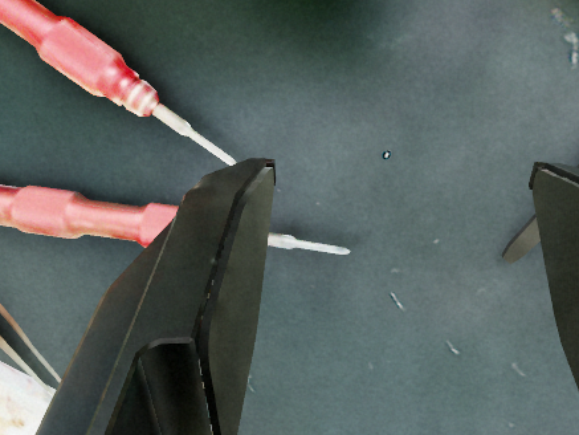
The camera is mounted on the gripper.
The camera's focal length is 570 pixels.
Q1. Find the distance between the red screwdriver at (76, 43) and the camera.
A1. 14.6 cm

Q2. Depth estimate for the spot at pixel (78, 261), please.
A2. 17.9 cm

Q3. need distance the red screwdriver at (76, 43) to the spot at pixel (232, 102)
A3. 4.1 cm

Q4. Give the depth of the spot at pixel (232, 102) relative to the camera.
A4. 15.3 cm

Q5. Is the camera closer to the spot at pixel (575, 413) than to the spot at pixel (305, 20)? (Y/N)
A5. N

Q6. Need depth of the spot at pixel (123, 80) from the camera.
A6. 14.8 cm

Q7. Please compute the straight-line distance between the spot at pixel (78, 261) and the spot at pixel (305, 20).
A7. 9.9 cm

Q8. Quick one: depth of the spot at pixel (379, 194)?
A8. 15.4 cm

